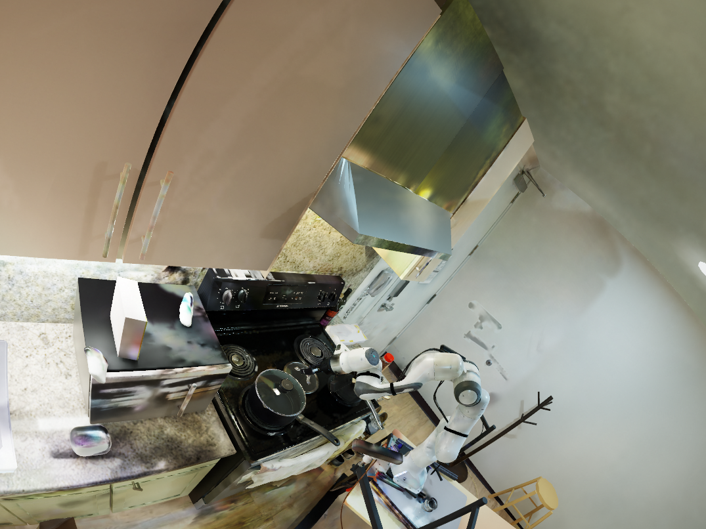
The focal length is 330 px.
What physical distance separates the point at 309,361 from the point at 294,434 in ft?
1.37

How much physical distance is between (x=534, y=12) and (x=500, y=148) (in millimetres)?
595

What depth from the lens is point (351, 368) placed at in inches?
47.04

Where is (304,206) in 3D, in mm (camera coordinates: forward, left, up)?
(796, 120, 144)

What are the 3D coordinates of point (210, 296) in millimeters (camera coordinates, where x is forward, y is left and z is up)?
(1129, 525, -122)

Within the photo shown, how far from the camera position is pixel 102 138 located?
0.39m

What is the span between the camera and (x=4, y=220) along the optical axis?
1.078 feet

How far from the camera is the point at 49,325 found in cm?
80.3

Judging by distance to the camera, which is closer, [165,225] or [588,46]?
[165,225]

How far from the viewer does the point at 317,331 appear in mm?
1726

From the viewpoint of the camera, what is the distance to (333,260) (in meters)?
1.63

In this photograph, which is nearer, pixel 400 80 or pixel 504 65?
pixel 400 80

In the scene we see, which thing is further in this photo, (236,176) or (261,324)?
(261,324)

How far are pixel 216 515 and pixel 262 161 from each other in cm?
181.6

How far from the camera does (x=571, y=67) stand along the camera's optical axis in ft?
2.79

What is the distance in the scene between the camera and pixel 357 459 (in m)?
2.22

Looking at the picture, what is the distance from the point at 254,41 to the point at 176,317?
830 mm
